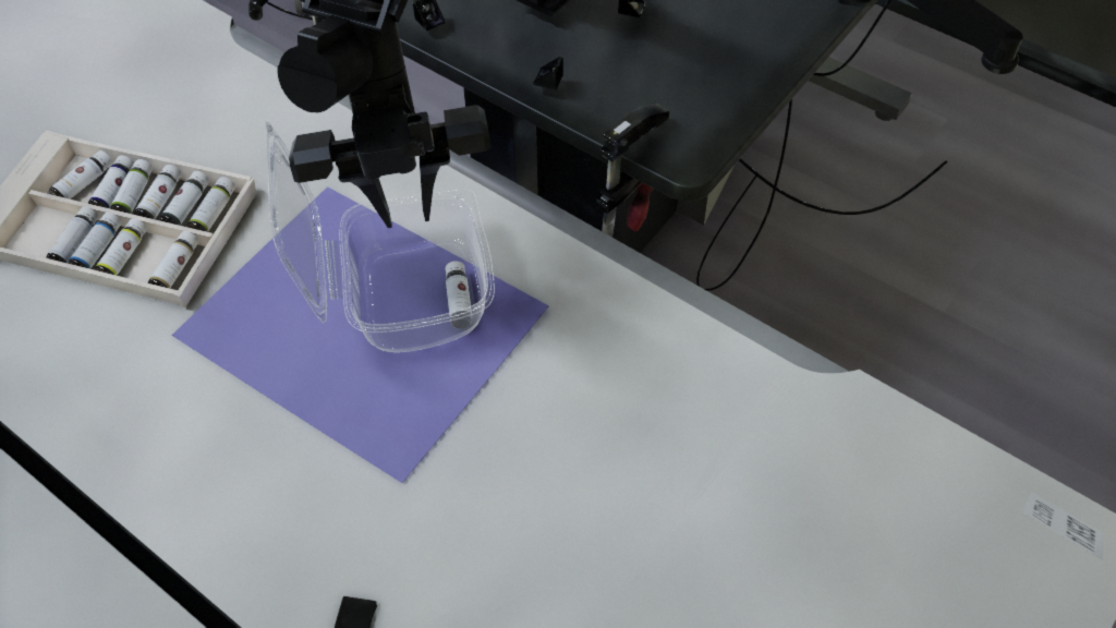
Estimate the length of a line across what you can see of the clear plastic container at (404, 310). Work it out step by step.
Actual size ≈ 17.3 cm
Edge pixels: (329, 284), (491, 262)
Apparent size = √((491 - 329)² + (284 - 262)²) = 163 px
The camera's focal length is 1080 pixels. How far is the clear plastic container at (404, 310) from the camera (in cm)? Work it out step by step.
Depth = focal length × actual size / apparent size = 1080 × 17.3 / 163 = 114.6 cm
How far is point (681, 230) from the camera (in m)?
2.206
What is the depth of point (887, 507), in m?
1.053
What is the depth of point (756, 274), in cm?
213.7
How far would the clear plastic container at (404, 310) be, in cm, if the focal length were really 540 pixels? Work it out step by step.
Depth = focal length × actual size / apparent size = 540 × 17.3 / 163 = 57.3 cm
